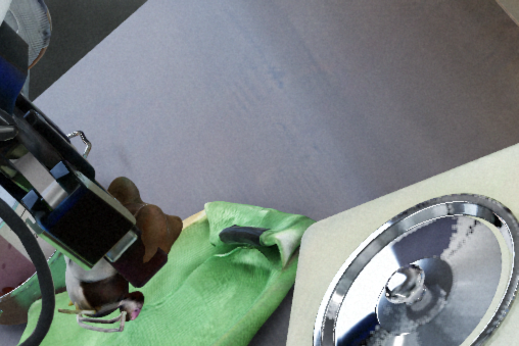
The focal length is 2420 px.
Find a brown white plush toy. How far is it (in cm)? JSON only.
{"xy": [88, 288], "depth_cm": 113.9}
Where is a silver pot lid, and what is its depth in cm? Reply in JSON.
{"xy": [431, 263], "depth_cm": 94.9}
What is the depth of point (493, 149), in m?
1.156
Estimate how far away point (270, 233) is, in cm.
117.9
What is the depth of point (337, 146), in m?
1.236
